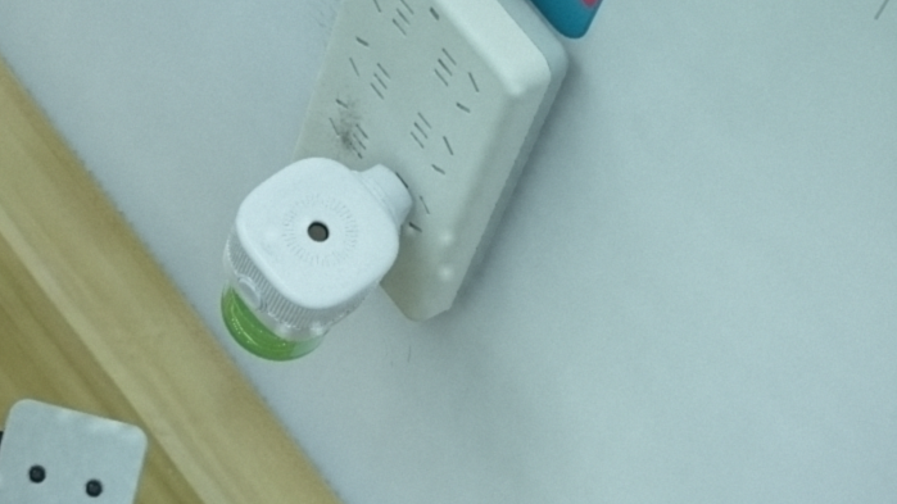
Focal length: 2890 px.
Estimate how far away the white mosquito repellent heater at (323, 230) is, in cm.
110.0
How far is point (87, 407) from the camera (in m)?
1.324
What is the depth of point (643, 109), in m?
1.010
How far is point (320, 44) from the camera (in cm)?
116.7
